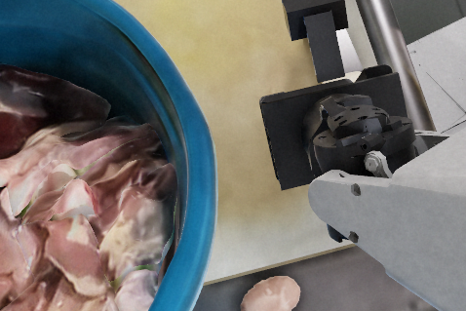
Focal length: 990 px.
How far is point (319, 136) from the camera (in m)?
0.61
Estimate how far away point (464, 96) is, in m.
1.55
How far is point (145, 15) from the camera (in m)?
0.93
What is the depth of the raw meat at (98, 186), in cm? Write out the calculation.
Real span ≈ 10.9 cm
Endpoints: (43, 220), (163, 146)
Span in pixels = sqrt((163 - 43)^2 + (220 - 146)^2) = 141 px
Depth = focal length * real span / span in pixels = 990 * 10.9 / 141 = 76.5 cm
